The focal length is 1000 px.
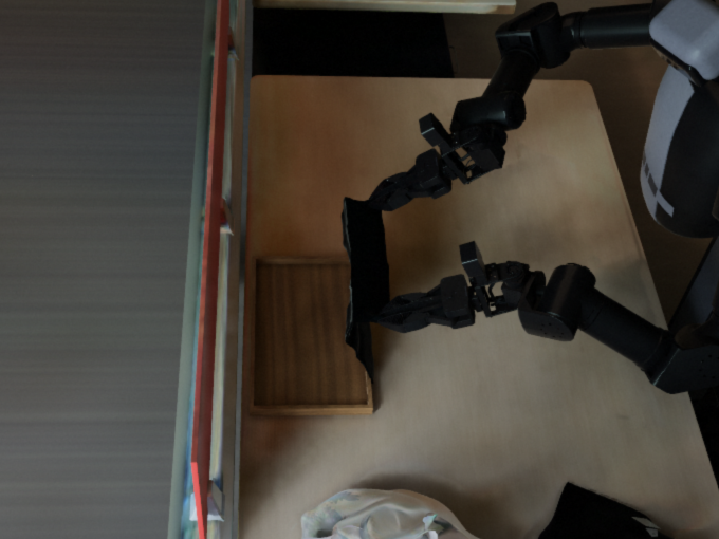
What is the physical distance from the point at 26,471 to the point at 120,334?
0.491 m

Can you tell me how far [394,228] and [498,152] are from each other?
0.440 metres

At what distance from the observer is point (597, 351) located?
2.118 m

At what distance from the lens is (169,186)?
335.8 cm

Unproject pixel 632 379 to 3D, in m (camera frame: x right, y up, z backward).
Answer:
(0.565, -0.228, -2.077)

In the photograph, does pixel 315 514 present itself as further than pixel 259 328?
No

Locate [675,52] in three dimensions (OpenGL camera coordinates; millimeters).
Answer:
(530, 365, -1684)

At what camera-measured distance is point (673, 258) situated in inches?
130.34

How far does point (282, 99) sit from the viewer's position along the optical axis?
2.561 meters

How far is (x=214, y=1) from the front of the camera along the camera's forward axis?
2.731m

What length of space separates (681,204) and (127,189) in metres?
2.016

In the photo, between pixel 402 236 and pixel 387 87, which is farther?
pixel 387 87

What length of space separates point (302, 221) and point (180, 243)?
1007 millimetres

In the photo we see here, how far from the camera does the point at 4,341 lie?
114.63 inches

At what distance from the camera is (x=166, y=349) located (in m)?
2.935

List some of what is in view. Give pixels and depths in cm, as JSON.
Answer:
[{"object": "wooden tray wall", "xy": [313, 411], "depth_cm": 195.7}, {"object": "black towel", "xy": [361, 219], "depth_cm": 200.0}]

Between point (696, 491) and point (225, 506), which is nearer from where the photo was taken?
point (225, 506)

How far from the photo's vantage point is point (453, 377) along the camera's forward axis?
2048 mm
